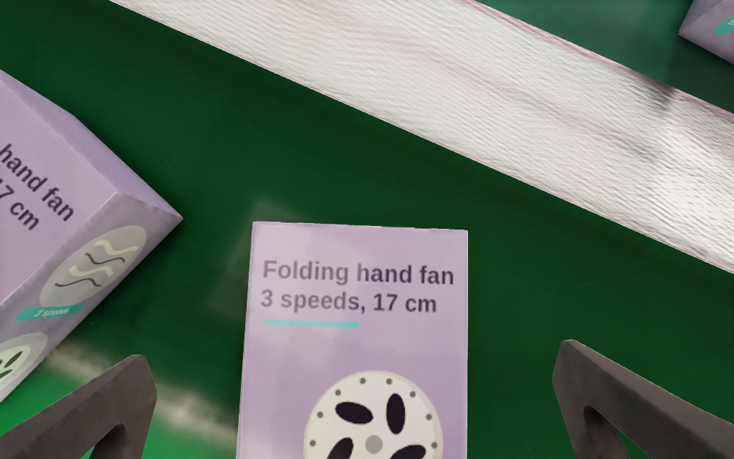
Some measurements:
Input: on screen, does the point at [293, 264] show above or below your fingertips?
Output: above
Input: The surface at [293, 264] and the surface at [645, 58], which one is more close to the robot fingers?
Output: the surface at [293, 264]
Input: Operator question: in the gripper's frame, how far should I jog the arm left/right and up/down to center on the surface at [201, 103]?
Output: 7.8 centimetres to the left / 2.9 centimetres up
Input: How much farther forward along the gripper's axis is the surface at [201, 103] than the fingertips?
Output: about 16.0 centimetres
